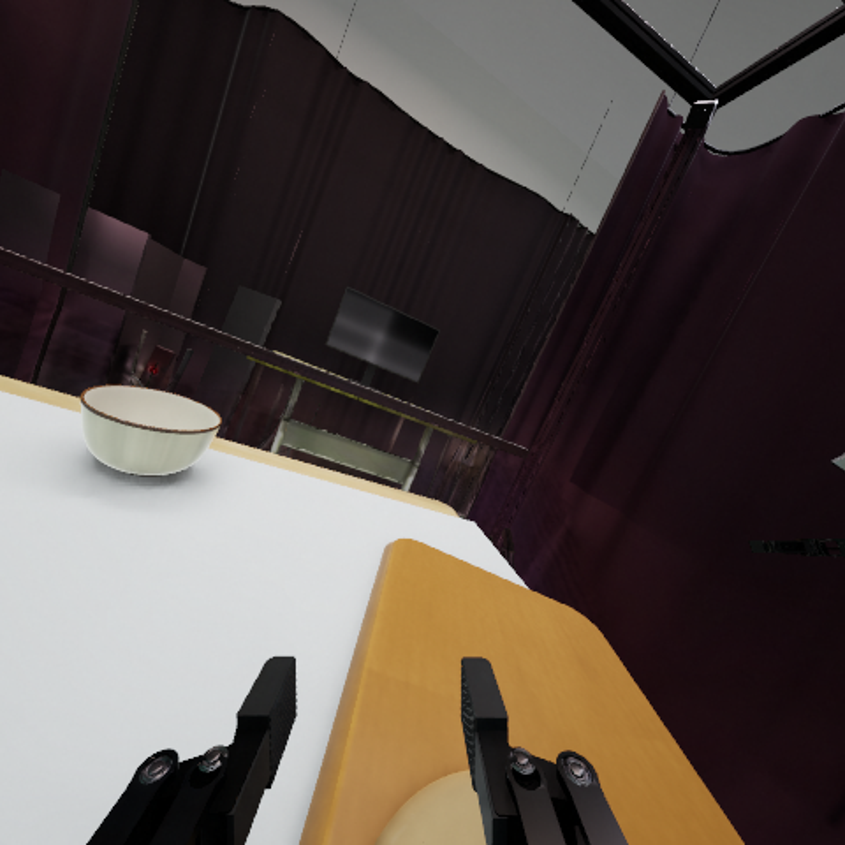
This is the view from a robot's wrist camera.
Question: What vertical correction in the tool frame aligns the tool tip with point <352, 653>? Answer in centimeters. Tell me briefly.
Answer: Shift 9.3 cm down.

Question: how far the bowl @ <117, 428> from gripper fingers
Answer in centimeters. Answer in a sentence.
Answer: The gap from the gripper tips to the bowl @ <117, 428> is around 31.5 cm.

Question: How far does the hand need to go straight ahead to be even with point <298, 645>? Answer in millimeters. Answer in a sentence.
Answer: The along-axis distance from the fingertips to point <298, 645> works out to 126 mm.

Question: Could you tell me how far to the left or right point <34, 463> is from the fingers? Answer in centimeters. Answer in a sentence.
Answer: I need to move sideways to line up with point <34, 463>, and the move is 31.2 cm left.

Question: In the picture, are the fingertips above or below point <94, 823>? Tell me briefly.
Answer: In the picture, the fingertips are above point <94, 823>.

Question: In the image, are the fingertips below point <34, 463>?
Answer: Yes.

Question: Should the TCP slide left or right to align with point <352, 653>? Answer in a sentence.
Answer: Relative to the end effector, point <352, 653> falls on the left.

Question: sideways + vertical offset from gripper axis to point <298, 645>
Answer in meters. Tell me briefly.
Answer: It's 0.065 m left and 0.081 m down.

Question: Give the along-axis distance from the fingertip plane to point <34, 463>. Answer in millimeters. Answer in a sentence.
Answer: The axial distance from the jaws to point <34, 463> is 193 mm.

